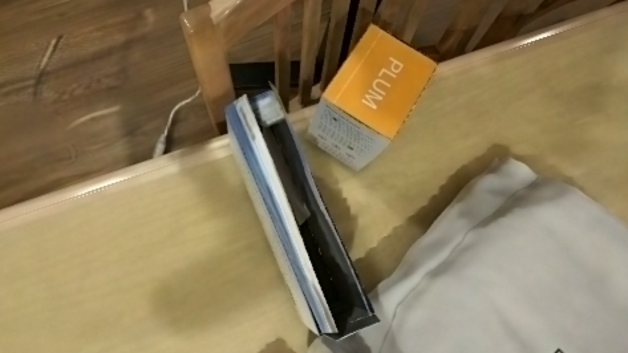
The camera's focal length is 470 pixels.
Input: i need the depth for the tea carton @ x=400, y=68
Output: approximately 412mm
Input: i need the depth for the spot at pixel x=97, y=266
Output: approximately 471mm
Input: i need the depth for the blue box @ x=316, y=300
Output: approximately 349mm
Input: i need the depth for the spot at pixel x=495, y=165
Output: approximately 514mm
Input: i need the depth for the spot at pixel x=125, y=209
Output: approximately 486mm
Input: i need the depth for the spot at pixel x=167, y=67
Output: approximately 1299mm
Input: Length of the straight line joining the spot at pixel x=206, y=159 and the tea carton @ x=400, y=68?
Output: approximately 228mm
